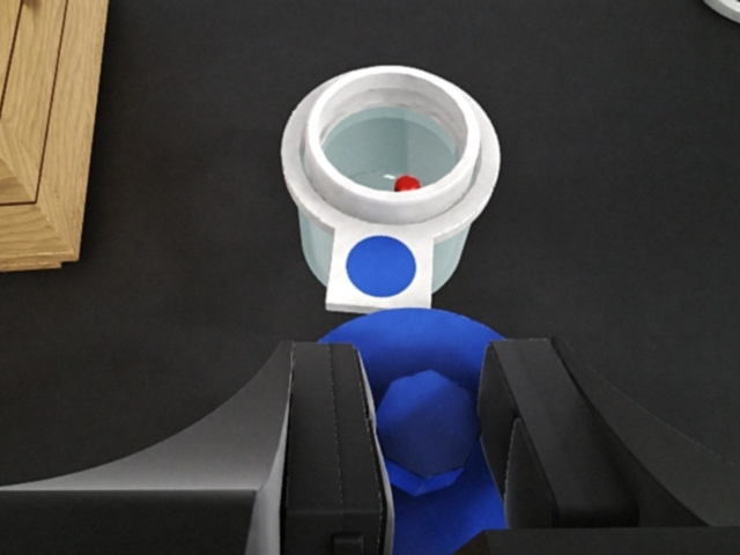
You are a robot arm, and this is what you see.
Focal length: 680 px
Looking at this photo, is the surface at (709, 95) or the surface at (504, 540) farther from where the picture was taken? Answer: surface at (709, 95)
Give me the difference in range between the jar seen at (431, 132) and the surface at (627, 475), the first being farther. I need it in metres. Digits only. Answer: 0.134
I want to know how far the surface at (29, 214) is from the camera. I need it in metres. Digits only. Answer: 0.194
Distance, the surface at (504, 540) to the jar seen at (431, 132), in metres? Digits only. Answer: 0.199
